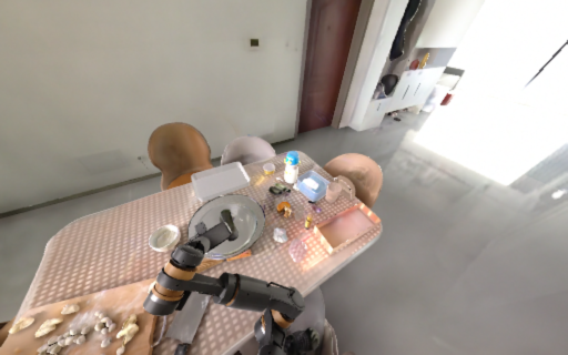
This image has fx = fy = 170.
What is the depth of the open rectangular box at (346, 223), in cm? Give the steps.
True size: about 14.6 cm
Edge pixels: (339, 212), (355, 239)
Apparent size = sqrt((355 - 339)^2 + (239 - 212)^2) = 31 px
Distance = focal length * true size / apparent size = 170 * 14.6 / 31 = 80.1 cm
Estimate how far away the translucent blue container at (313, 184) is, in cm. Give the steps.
True size: about 18.2 cm
Edge pixels: (300, 175), (325, 195)
Apparent size = sqrt((325 - 300)^2 + (195 - 175)^2) = 32 px
Distance = focal length * true size / apparent size = 170 * 18.2 / 32 = 96.7 cm
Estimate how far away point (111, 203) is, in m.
1.745
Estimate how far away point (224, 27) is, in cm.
153.9
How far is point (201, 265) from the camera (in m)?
0.629
